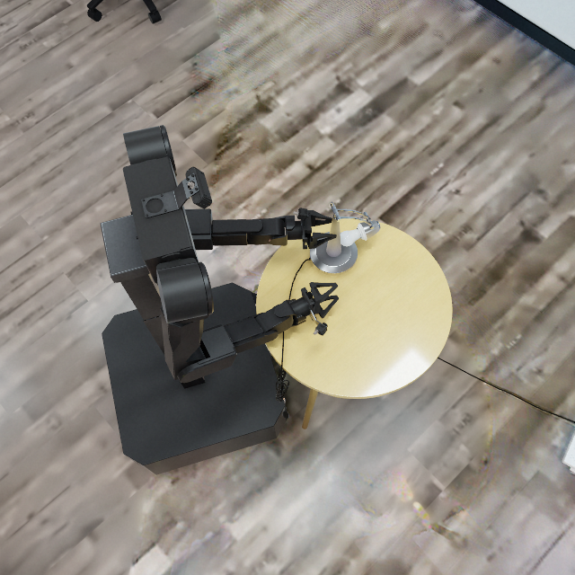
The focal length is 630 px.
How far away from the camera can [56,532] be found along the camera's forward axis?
240.1 centimetres

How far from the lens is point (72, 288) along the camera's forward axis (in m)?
2.841

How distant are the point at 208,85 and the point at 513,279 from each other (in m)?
1.820

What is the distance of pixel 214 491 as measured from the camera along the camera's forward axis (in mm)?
2446

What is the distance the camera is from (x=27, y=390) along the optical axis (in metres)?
2.645

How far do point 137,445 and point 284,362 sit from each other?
735mm

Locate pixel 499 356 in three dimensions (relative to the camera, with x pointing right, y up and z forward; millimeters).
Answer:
(881, -286, 2642)

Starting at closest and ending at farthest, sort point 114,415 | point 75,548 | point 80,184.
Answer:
point 75,548 < point 114,415 < point 80,184

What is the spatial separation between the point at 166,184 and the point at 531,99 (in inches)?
95.61

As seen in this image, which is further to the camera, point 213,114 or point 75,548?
point 213,114

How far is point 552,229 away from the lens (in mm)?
2892

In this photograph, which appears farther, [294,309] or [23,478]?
[23,478]

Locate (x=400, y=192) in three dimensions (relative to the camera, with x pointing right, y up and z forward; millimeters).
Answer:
(534, 449, 3004)

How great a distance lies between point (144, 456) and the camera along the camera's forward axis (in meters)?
2.262

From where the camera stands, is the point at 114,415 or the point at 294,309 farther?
the point at 114,415

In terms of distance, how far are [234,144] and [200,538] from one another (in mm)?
1830

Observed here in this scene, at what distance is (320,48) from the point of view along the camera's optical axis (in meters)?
3.415

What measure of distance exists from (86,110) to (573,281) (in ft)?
8.238

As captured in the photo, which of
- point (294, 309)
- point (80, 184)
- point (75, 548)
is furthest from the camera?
point (80, 184)

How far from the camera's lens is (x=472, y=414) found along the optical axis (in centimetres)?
254.1

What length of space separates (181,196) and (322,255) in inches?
27.66

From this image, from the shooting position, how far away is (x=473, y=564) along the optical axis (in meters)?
2.307

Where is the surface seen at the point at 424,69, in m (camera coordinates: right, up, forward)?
(0.718, 1.143, 3.326)
